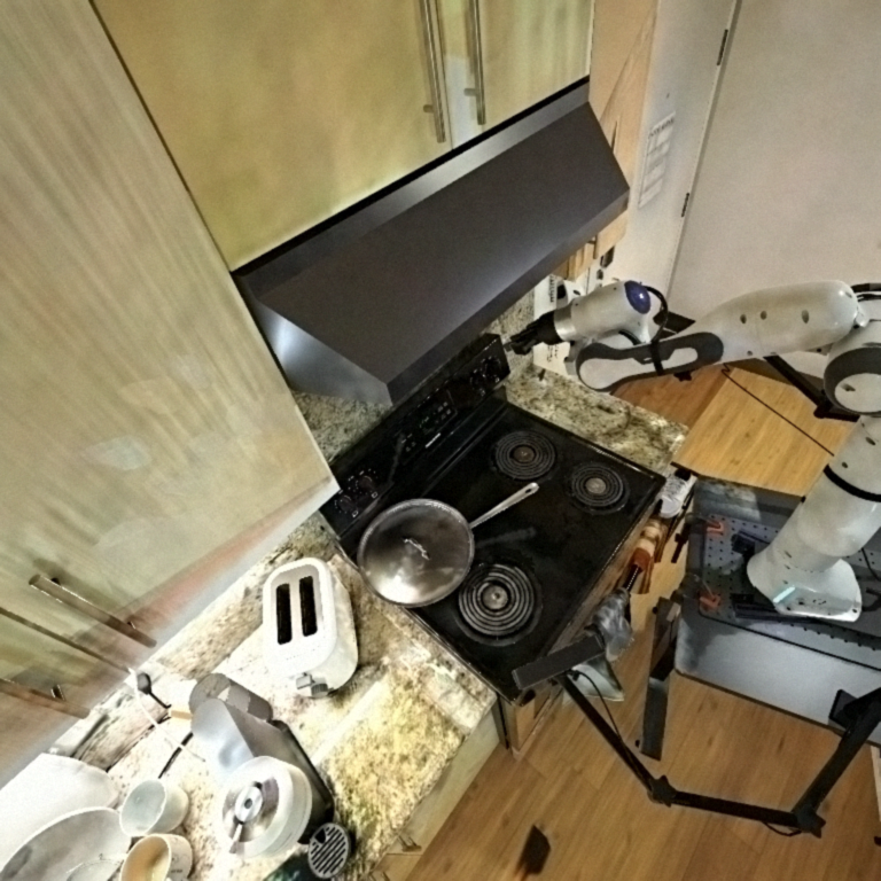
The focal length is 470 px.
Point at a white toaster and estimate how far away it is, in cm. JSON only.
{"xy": [327, 645], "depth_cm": 104.5}
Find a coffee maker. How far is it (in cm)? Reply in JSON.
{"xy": [260, 803], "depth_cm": 76.8}
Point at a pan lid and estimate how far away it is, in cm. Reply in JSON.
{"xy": [413, 568], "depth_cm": 121.7}
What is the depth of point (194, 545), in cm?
64.9
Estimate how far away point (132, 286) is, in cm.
46.0
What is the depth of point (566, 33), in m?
0.76
